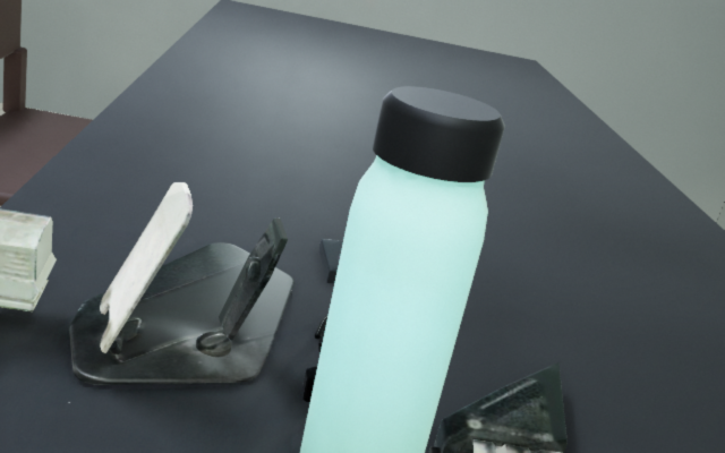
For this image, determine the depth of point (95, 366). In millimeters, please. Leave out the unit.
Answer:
498
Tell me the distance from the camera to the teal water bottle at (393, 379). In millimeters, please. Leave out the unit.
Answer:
353
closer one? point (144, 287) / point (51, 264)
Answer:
point (144, 287)
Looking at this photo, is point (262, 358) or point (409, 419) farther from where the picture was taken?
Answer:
point (262, 358)
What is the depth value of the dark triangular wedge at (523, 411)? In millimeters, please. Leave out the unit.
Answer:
514
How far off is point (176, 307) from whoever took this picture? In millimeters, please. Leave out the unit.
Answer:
590
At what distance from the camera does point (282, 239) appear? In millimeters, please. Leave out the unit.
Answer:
481
